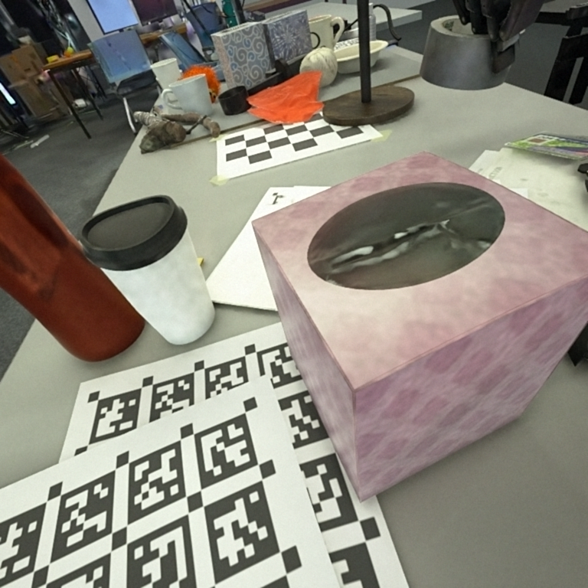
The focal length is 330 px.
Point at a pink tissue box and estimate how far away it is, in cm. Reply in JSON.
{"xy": [388, 269], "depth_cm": 12.7}
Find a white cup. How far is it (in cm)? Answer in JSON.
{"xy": [154, 294], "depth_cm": 24.1}
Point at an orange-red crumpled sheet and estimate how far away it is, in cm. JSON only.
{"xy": [297, 99], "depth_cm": 68.7}
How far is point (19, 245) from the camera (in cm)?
22.3
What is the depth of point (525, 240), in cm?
12.6
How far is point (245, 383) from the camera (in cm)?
25.3
